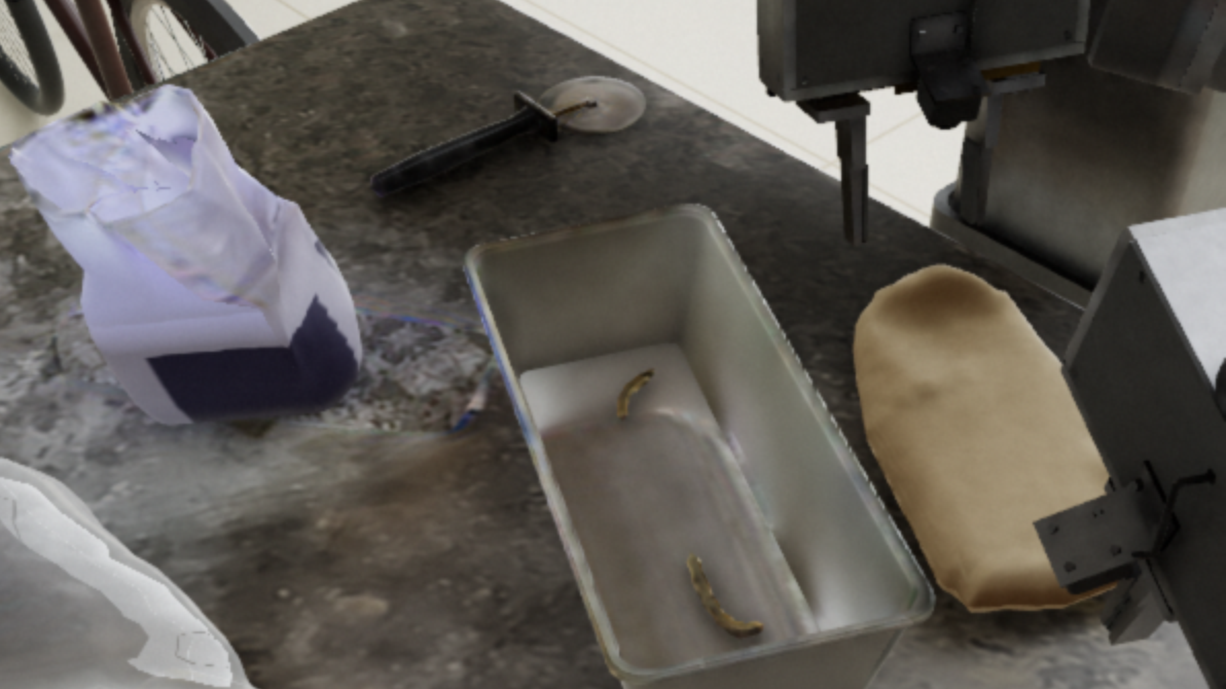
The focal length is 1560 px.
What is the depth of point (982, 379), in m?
0.764
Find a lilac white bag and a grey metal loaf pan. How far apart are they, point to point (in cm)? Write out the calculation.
Lilac white bag: pixel (134, 208), depth: about 81.3 cm
Grey metal loaf pan: pixel (842, 585), depth: about 67.9 cm
Gap across the image: about 38.5 cm
Depth gap = 81.3 - 67.9 = 13.4 cm
Distance = sqrt(gap across the image^2 + depth gap^2) = sqrt(38.5^2 + 13.4^2) = 40.8 cm
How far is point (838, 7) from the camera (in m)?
0.736
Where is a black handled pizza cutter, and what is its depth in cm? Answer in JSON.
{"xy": [595, 112], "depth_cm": 101.0}
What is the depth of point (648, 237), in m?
0.811
